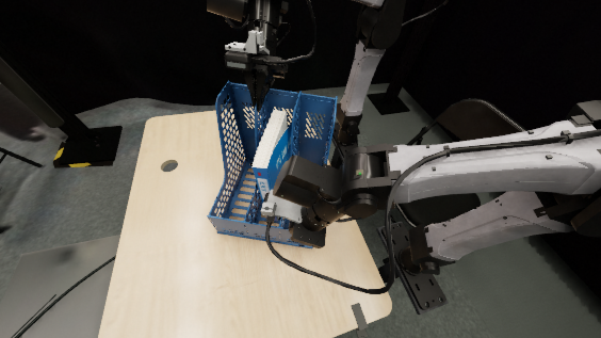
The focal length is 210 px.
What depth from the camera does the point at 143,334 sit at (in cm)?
41.9

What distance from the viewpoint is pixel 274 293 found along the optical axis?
468mm

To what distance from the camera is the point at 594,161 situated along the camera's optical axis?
165 millimetres

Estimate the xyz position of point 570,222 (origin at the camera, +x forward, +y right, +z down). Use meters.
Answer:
(0.225, 0.314, 0.062)

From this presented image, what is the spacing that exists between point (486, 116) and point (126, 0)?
5.726ft

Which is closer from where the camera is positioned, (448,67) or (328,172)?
(328,172)

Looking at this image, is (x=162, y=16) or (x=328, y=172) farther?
(x=162, y=16)

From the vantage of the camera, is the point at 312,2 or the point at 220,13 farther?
the point at 312,2

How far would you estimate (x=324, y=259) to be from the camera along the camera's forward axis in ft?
1.695

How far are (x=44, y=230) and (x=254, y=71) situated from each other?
1.472m

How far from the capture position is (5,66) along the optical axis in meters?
0.881

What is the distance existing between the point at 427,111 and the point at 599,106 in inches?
67.99

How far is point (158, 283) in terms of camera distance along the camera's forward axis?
0.473 metres

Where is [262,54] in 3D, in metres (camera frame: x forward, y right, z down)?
(0.394, -0.068, -0.213)

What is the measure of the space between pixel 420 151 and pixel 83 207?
1641mm

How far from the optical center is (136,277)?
1.570 ft

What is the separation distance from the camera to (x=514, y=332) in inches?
35.53

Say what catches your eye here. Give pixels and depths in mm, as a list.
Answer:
- dark grey clip (361, 318): 443 mm
- blue plastic file rack (249, 145): 644 mm
